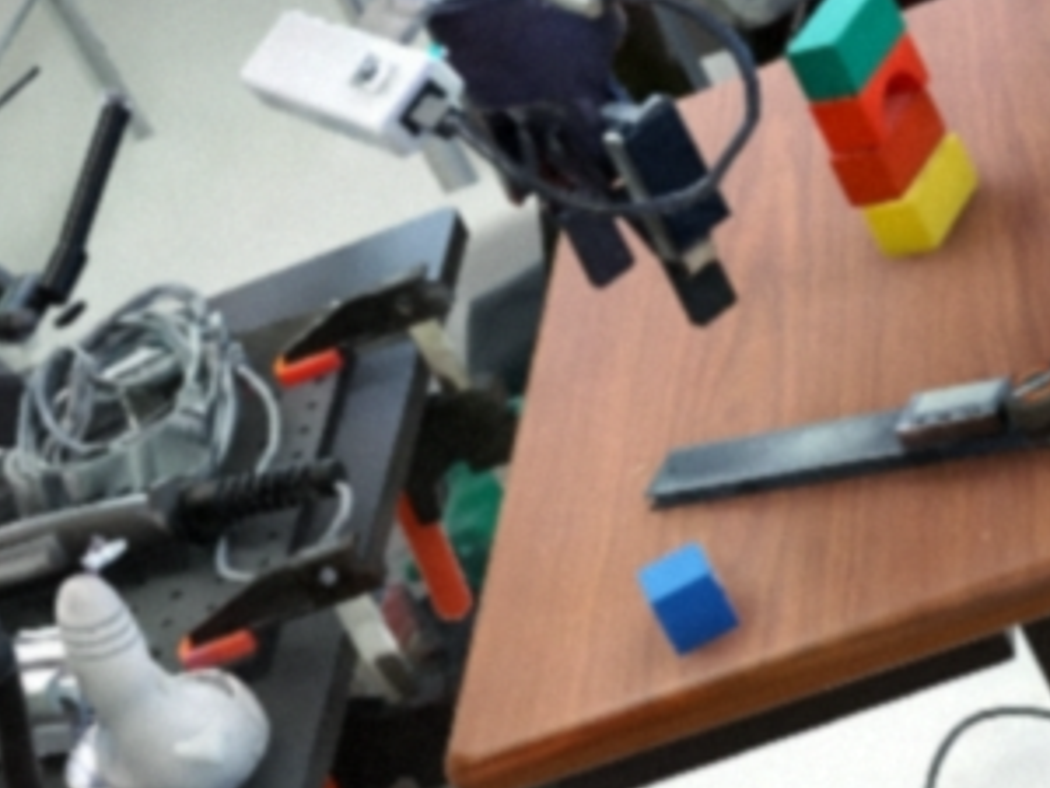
- the blue block @ [680, 583] grip opening: 3 cm
- depth of the red block @ [866, 187]: 160 cm
- range the angle ruler @ [929, 425] to the white rounded gadget @ [134, 754]: 38 cm
